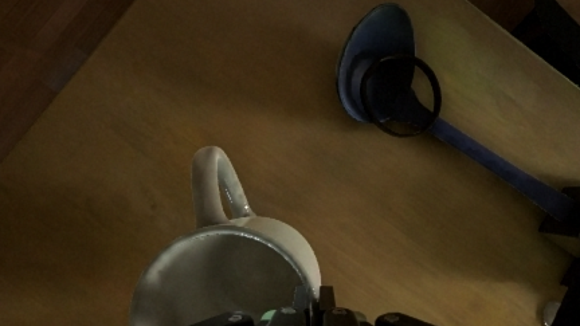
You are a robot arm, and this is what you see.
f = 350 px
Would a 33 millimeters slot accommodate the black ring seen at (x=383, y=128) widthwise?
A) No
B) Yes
A) No
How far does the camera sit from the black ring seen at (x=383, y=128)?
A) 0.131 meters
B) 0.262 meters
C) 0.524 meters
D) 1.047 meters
B) 0.262 meters
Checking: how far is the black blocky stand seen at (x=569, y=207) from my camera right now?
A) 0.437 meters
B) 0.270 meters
B) 0.270 meters
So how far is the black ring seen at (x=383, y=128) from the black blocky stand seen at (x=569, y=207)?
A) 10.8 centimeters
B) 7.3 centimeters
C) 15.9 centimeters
C) 15.9 centimeters
